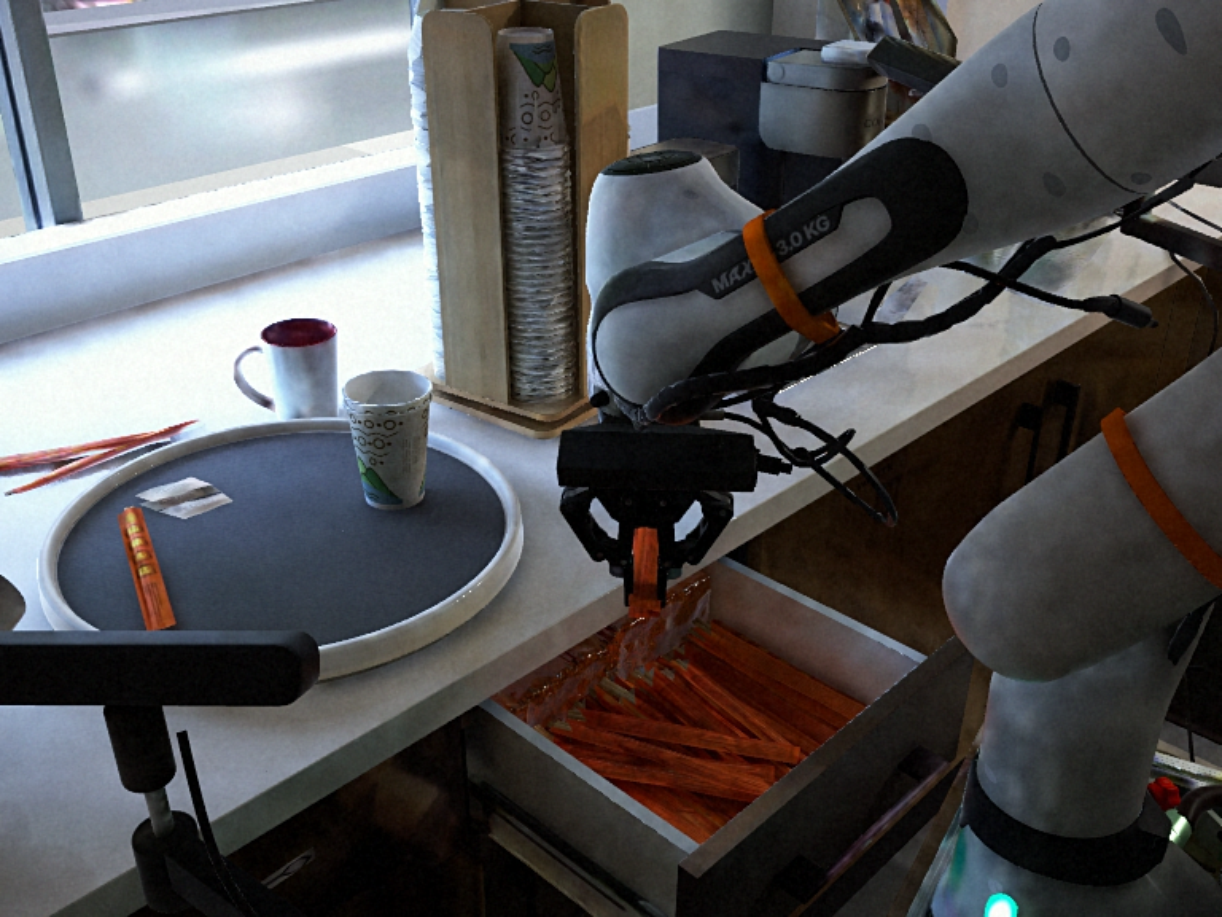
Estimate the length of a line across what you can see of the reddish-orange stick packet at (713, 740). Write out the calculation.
Physical size ≈ 22.3 cm
Edge pixels: (566, 713), (798, 756)
Apparent size = sqrt((798 - 566)^2 + (756 - 713)^2) = 236 px
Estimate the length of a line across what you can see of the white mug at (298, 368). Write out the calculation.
Physical size ≈ 12.2 cm
Edge pixels: (232, 371), (337, 367)
Apparent size = sqrt((337 - 232)^2 + (371 - 367)^2) = 105 px
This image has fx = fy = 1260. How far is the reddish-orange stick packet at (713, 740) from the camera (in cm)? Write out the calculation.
Distance from the camera = focal length * physical size / apparent size = 1260 * 22.3 / 236 = 119.1 cm
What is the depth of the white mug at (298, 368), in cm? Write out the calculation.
Distance from the camera = focal length * physical size / apparent size = 1260 * 12.2 / 105 = 146.4 cm
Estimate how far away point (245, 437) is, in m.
1.405
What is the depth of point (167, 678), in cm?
58.0
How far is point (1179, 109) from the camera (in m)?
0.567
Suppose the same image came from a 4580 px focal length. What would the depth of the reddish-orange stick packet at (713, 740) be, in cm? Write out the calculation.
Distance from the camera = focal length * physical size / apparent size = 4580 * 22.3 / 236 = 432.8 cm
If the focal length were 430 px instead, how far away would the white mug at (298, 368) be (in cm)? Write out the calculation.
Distance from the camera = focal length * physical size / apparent size = 430 * 12.2 / 105 = 50.0 cm
